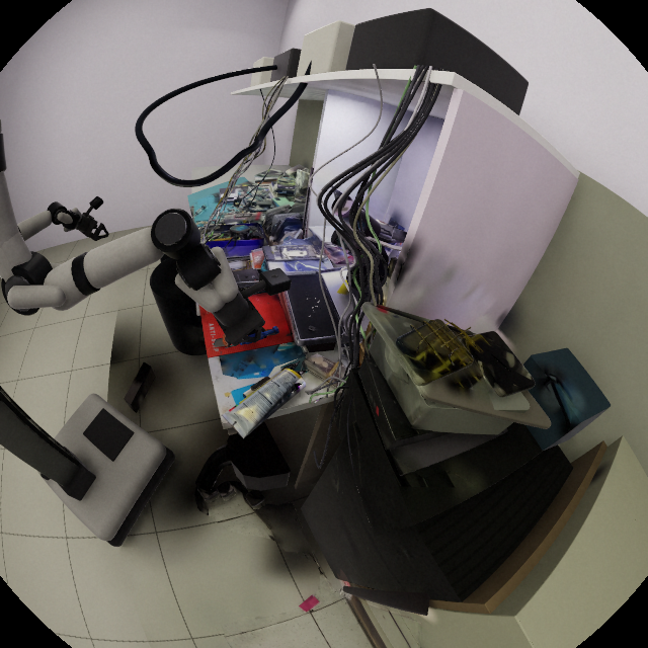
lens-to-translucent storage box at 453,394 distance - 28 centimeters
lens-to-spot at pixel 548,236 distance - 46 centimeters
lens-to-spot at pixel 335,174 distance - 72 centimeters
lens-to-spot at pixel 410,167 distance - 72 centimeters
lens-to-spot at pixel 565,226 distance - 43 centimeters
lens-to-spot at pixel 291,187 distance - 111 centimeters
